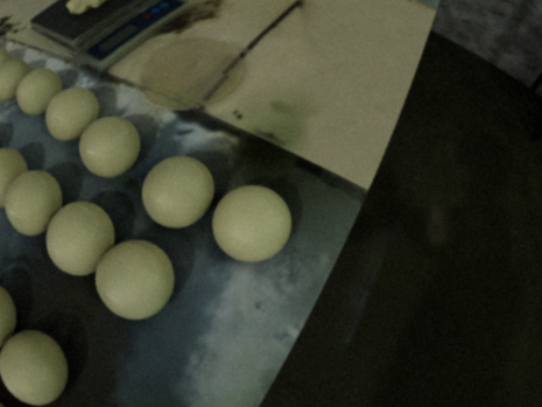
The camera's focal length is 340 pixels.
Question: Let me know the depth of pixel (x=70, y=336).
(A) 5 inches
(B) 9 inches
Answer: B

Question: Give me the depth of pixel (x=464, y=215).
(A) 49 inches
(B) 79 inches
Answer: A

Question: Tell me if the translucent round disc at (x=212, y=71) is nearer to the camera than 30 inches.
(A) Yes
(B) No
Answer: A

Question: So how far away from us is pixel (x=22, y=267) in this picture?
(A) 9 inches
(B) 2 inches
(C) 4 inches
(D) 6 inches
Answer: A

Question: I want to know how far pixel (x=353, y=336) is from the camera.
(A) 84 inches
(B) 40 inches
Answer: B

Question: Find the real distance, not the image one, between pixel (x=22, y=267) and the translucent round disc at (x=212, y=71).
(A) 11 inches
(B) 20 inches
(C) 38 inches
(D) 6 inches
Answer: A

